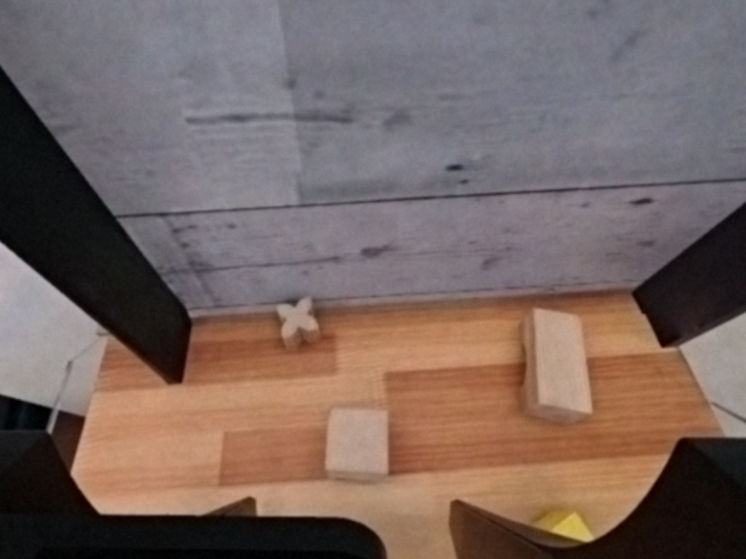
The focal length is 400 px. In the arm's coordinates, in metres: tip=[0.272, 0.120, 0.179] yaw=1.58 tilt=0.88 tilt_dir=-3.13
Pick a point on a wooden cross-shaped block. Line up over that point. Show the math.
Wooden cross-shaped block: pixel (300, 329)
Where the gripper would land: (352, 510)
Offset right in the image ~ -0.033 m
Offset up in the image ~ 0.099 m
Image right, in the arm's axes = (cos(yaw), sin(yaw)) = (cos(1.58), sin(1.58)) = (-0.009, 1.000)
Image up, in the arm's axes = (-sin(yaw), cos(yaw)) = (-1.000, -0.009)
Move = offset right * image right + offset up * image up = -0.033 * (-0.009, 1.000) + 0.099 * (-1.000, -0.009) = (-0.099, -0.034) m
Target = tip + move = (0.272, 0.120) + (-0.099, -0.034) = (0.173, 0.086) m
Length of the move = sqrt((-0.099)**2 + (-0.034)**2) = 0.105 m
Already lined up (within 0.02 m)? 0.105 >= 0.02, so no
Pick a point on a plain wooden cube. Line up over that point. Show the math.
Plain wooden cube: pixel (351, 435)
Where the gripper would land: (352, 510)
Offset right in the image ~ 0.000 m
Offset up in the image ~ 0.031 m
Image right, in the arm's axes = (cos(yaw), sin(yaw)) = (cos(1.58), sin(1.58)) = (-0.009, 1.000)
Image up, in the arm's axes = (-sin(yaw), cos(yaw)) = (-1.000, -0.009)
Move = offset right * image right + offset up * image up = 0.000 * (-0.009, 1.000) + 0.031 * (-1.000, -0.009) = (-0.031, 0.000) m
Target = tip + move = (0.272, 0.120) + (-0.031, 0.000) = (0.241, 0.120) m
Length of the move = sqrt((-0.031)**2 + 0.000**2) = 0.031 m
Already lined up (within 0.02 m)? 0.031 >= 0.02, so no
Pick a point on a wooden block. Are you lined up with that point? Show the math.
Wooden block: pixel (562, 375)
Where the gripper would land: (352, 510)
Offset right in the image ~ 0.125 m
Offset up in the image ~ 0.067 m
Image right, in the arm's axes = (cos(yaw), sin(yaw)) = (cos(1.58), sin(1.58)) = (-0.009, 1.000)
Image up, in the arm's axes = (-sin(yaw), cos(yaw)) = (-1.000, -0.009)
Move = offset right * image right + offset up * image up = 0.125 * (-0.009, 1.000) + 0.067 * (-1.000, -0.009) = (-0.068, 0.124) m
Target = tip + move = (0.272, 0.120) + (-0.068, 0.124) = (0.204, 0.244) m
Length of the move = sqrt((-0.068)**2 + 0.124**2) = 0.141 m
Lined up (within 0.02 m)? 0.141 >= 0.02, so no
